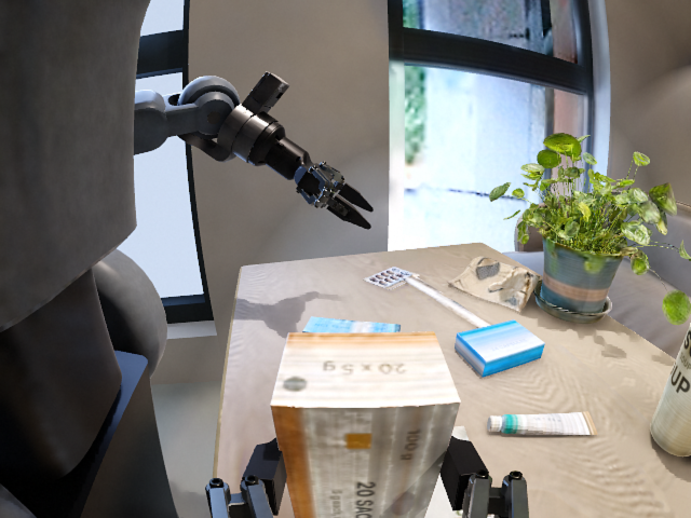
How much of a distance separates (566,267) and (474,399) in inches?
10.97

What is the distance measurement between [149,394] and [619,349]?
591 mm

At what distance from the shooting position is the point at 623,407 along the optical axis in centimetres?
30.5

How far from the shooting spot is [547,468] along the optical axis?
0.831ft

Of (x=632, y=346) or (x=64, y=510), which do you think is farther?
(x=632, y=346)

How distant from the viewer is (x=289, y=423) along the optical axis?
131mm

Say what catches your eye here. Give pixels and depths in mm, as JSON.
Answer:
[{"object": "silver blister pack", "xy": [393, 273], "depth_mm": 700}, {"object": "beige crumpled packet", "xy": [492, 284], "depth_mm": 613}, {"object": "white tube", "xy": [536, 426], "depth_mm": 293}, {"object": "plant pot saucer", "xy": [561, 313], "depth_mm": 501}, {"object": "green potted plant", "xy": [594, 254], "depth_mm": 442}]

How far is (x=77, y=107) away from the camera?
9.9cm

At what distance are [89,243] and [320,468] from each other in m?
0.14

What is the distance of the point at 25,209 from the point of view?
7.9 centimetres

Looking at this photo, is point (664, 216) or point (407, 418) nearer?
point (407, 418)

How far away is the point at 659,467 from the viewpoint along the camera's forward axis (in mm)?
212

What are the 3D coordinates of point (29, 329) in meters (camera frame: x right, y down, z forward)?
(-0.134, 0.030, 0.107)

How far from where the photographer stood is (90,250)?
4.75 inches

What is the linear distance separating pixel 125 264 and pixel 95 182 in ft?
0.46

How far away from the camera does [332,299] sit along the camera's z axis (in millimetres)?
605

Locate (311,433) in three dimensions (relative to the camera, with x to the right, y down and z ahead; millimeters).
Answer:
(-14, 71, 133)

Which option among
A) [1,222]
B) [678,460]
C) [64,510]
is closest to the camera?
[1,222]
